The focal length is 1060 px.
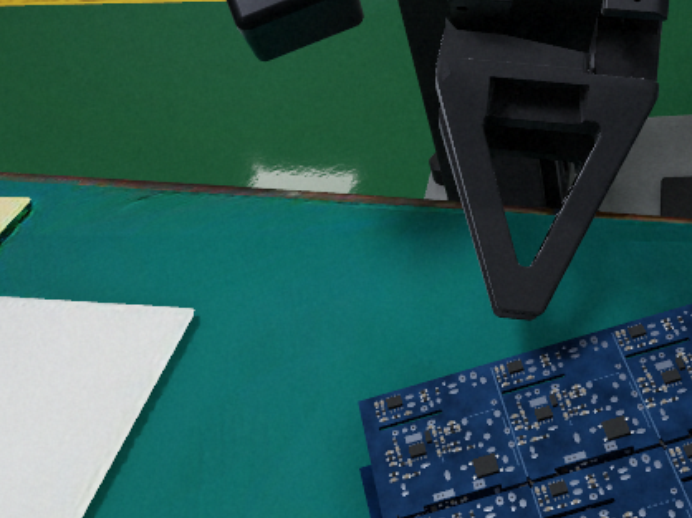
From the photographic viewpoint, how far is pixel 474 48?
324mm

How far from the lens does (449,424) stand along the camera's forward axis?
343 mm

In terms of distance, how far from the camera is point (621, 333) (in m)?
0.351

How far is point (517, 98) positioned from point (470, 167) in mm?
26

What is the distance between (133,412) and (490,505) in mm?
154

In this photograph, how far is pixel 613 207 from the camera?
3.898 feet

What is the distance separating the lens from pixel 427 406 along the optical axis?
0.351 m

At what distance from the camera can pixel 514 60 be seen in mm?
322

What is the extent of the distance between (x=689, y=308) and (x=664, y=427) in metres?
0.049

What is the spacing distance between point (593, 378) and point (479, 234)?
2.40 inches

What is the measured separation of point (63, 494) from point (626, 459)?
20.2 cm

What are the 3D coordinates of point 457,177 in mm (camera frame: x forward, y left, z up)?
(376, -40, 29)

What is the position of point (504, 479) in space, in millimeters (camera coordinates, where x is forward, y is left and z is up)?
(324, -49, -68)

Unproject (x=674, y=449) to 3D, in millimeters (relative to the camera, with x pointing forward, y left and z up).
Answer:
(316, -99, -58)

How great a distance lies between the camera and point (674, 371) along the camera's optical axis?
1.095 ft

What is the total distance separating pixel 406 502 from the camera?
1.075 ft

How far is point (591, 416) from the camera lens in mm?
332

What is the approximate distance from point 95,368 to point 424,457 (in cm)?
15.7
